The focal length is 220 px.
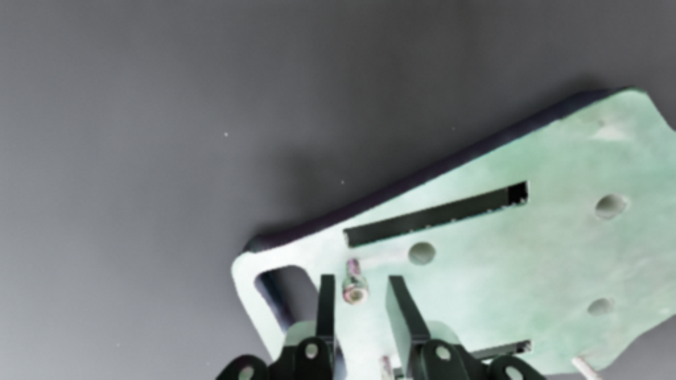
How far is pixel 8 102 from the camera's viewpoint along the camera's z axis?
0.12m

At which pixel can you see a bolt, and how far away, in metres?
(355, 296), 0.108 metres

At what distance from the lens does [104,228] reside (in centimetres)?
14.1

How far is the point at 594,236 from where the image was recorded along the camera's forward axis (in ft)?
0.40

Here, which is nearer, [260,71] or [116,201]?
[260,71]

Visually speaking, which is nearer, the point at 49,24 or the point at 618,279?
the point at 49,24

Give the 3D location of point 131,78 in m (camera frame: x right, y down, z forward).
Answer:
(-0.106, -0.057, 0.115)

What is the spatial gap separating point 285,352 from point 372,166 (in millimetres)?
96

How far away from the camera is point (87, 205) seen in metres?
0.14

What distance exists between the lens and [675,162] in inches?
4.33

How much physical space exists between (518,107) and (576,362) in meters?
0.17

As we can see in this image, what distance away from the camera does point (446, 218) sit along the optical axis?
120 mm

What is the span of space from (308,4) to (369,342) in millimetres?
195

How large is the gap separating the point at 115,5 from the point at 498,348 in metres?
0.29

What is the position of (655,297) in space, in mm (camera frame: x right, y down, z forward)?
(194, 66, 136)

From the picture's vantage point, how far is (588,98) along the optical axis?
0.11m

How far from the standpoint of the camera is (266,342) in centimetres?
14.4
